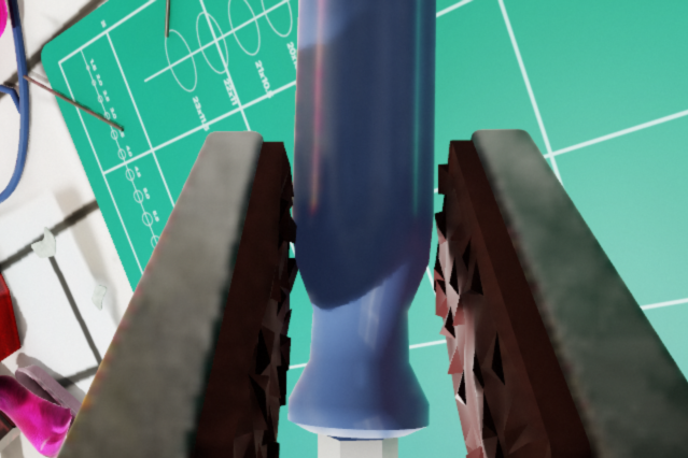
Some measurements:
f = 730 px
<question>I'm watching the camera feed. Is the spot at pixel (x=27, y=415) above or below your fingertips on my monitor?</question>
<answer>Below.</answer>
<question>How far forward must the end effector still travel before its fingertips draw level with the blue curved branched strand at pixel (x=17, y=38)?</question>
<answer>0.250 metres.</answer>
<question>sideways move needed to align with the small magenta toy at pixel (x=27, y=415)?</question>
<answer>0.153 metres to the left.</answer>
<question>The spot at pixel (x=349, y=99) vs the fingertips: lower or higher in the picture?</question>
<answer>Higher.</answer>
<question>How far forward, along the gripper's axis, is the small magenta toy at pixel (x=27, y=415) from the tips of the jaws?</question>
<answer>0.195 metres.</answer>
